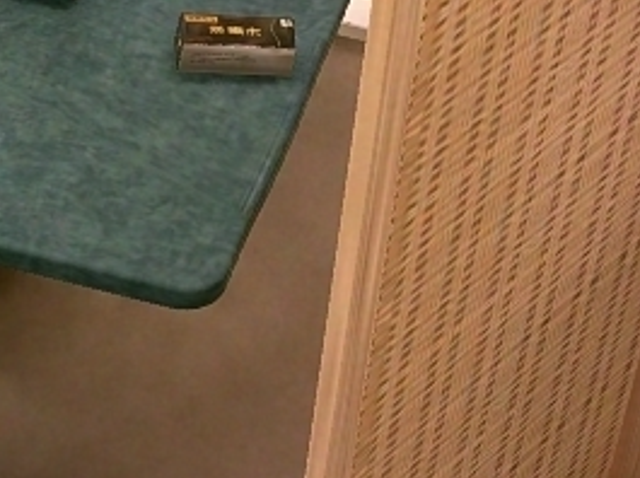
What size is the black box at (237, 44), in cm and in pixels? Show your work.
Real size: about 12.0 cm
Endpoints: (174, 41), (294, 47)
Size in pixels = sqrt((294 - 174)^2 + (47 - 41)^2) = 120 px
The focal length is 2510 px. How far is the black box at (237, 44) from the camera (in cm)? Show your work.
Depth = focal length * real size / size in pixels = 2510 * 12.0 / 120 = 251.0 cm
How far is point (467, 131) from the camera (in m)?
1.674
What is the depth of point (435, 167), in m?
1.666
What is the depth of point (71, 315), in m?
3.260
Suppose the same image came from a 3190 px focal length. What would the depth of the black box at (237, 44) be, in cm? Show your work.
Depth = focal length * real size / size in pixels = 3190 * 12.0 / 120 = 319.0 cm
